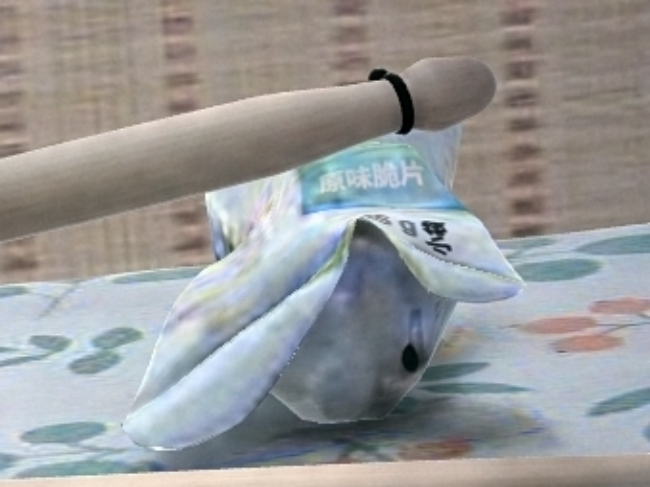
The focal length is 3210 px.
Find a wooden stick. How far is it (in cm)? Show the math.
Pixel: (23, 194)
Opposite edges: (67, 142), (87, 222)
Span in the image = √((87 − 67)² + (222 − 142)²) = 82 px
Actual span ≈ 1.5 cm
Depth = focal length × actual span / span in the image = 3210 × 1.5 / 82 = 58.7 cm
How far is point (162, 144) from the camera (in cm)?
59.1
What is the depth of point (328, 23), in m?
1.220
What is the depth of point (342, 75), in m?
1.226
